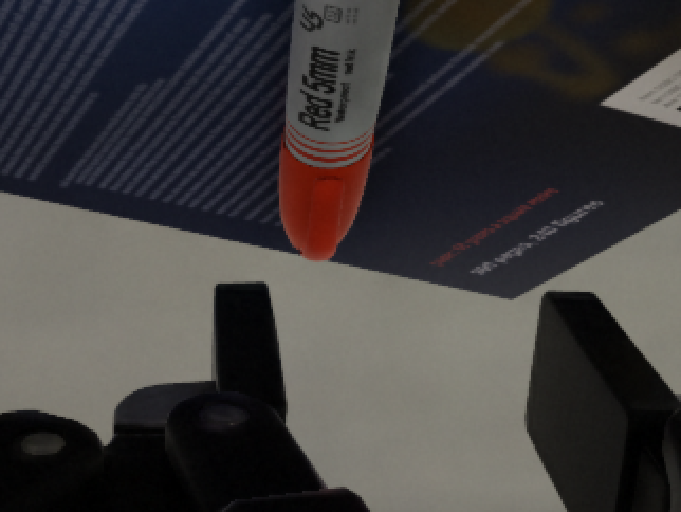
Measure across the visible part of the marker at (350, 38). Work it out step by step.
Real size ≈ 2.0 cm
Opposite edges: (292, 32), (390, 43)
Size in the image = √((390 - 292)² + (43 - 32)²) = 99 px
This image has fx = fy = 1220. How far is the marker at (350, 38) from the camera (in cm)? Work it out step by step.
Distance = focal length × real size / size in the image = 1220 × 2.0 / 99 = 24.6 cm
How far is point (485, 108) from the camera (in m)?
0.296
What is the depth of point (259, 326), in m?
0.152
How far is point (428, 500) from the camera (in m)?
0.484
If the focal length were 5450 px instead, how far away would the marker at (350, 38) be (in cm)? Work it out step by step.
Distance = focal length × real size / size in the image = 5450 × 2.0 / 99 = 110.1 cm
